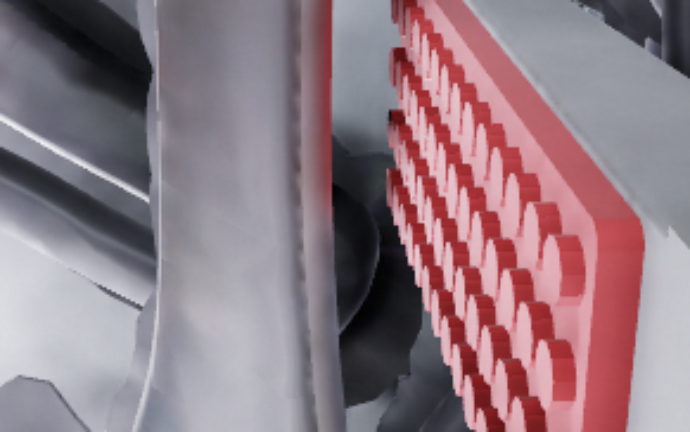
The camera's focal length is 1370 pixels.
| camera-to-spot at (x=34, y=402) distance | 24.4 centimetres |
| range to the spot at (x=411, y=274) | 21.1 centimetres |
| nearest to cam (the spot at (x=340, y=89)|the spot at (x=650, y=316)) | The spot at (x=650, y=316) |
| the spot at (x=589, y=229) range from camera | 5.8 centimetres |
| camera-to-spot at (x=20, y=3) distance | 19.1 centimetres |
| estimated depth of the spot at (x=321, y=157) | 10.2 centimetres |
